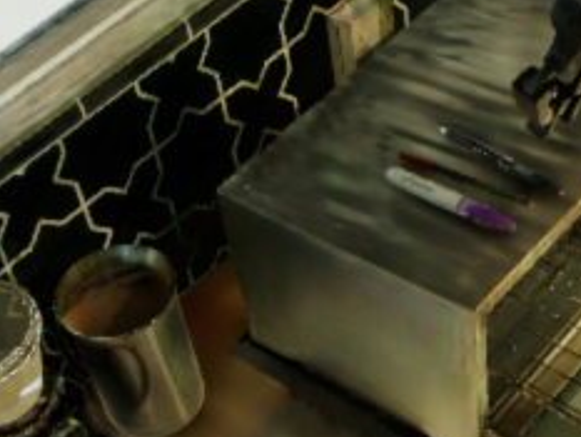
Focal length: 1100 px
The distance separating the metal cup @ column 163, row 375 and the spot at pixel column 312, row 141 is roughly 28.5 centimeters.
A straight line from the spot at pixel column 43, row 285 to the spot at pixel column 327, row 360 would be 31.3 centimeters long.
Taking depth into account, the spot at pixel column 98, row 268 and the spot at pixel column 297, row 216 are 24.4 centimeters apart.
